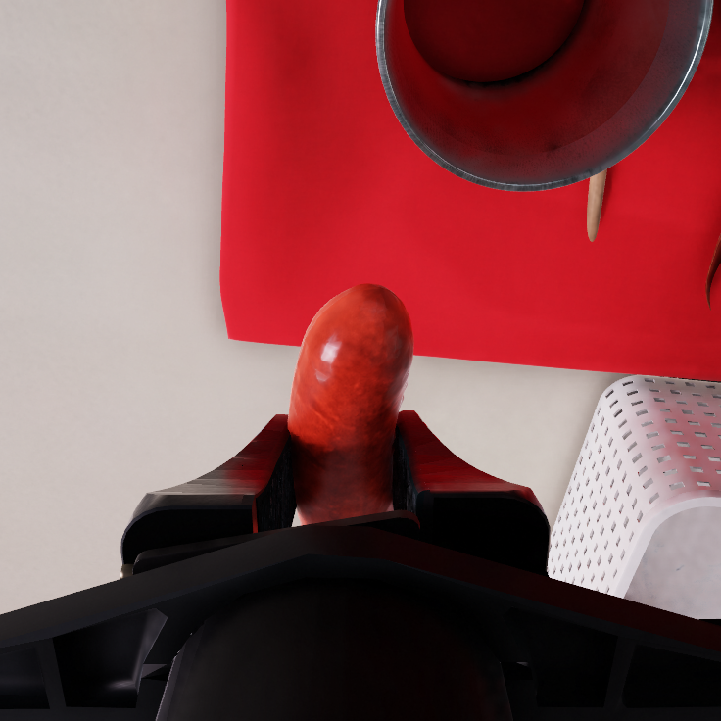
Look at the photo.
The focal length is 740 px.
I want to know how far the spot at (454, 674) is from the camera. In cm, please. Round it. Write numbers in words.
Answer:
ten centimetres
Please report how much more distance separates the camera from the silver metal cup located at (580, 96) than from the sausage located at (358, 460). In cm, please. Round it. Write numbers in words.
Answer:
three centimetres
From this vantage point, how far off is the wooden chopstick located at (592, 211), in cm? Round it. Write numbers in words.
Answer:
twenty-seven centimetres
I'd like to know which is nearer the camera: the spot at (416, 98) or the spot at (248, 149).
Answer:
the spot at (416, 98)
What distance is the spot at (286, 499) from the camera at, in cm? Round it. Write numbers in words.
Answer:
eighteen centimetres
